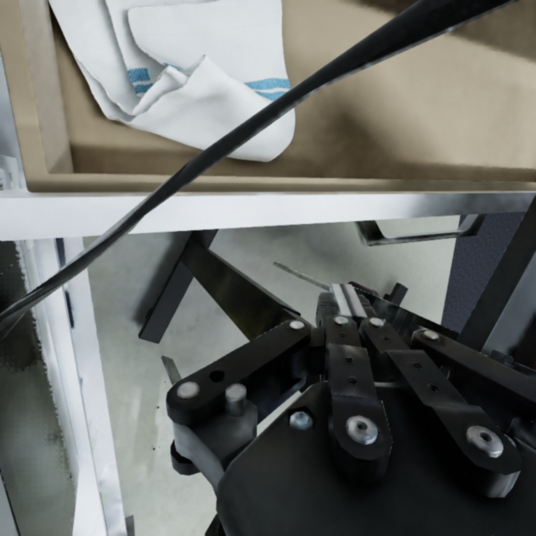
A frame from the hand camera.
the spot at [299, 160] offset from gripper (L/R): 1.2 cm left
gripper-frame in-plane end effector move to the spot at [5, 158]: 36.2 cm left / 6.5 cm up
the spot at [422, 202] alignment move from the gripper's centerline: 7.6 cm right / 3.9 cm up
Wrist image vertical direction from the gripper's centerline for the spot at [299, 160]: up
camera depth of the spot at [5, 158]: 36.8 cm
